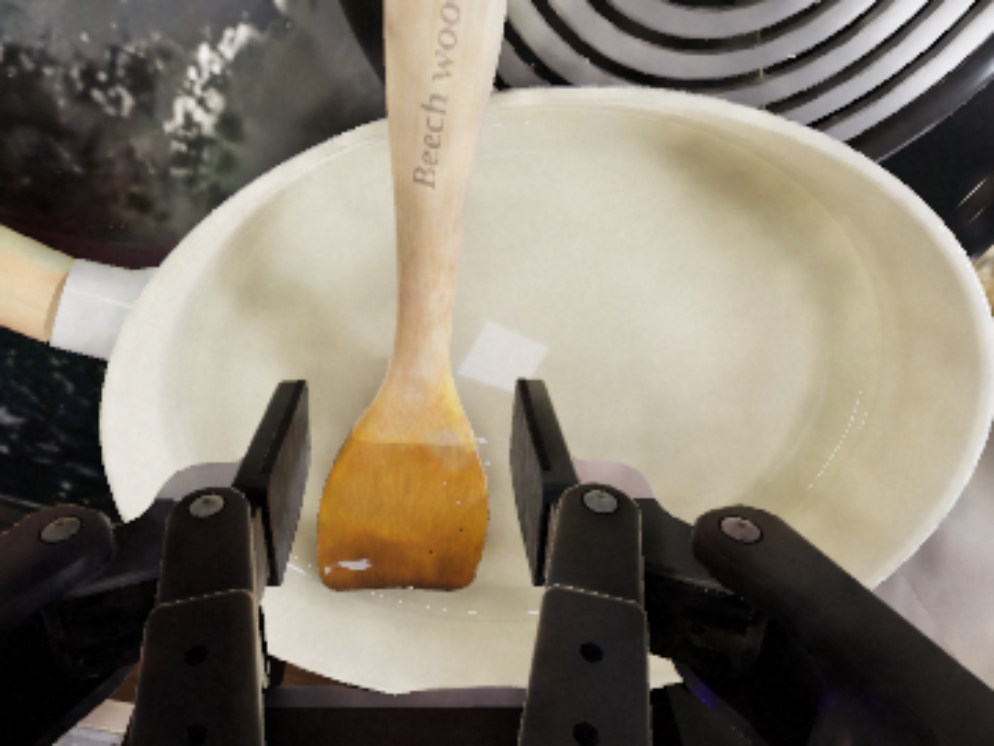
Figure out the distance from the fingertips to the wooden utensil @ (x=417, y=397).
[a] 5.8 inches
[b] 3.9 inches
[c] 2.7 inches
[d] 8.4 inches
c
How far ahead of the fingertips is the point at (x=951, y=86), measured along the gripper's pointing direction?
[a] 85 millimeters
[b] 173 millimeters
a
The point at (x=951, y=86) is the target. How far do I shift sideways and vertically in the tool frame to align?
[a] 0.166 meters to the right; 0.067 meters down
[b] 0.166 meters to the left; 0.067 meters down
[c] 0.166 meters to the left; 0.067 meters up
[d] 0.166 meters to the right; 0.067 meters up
d
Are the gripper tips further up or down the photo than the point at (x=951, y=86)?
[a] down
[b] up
a
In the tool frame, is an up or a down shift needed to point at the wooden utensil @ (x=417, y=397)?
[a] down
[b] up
a
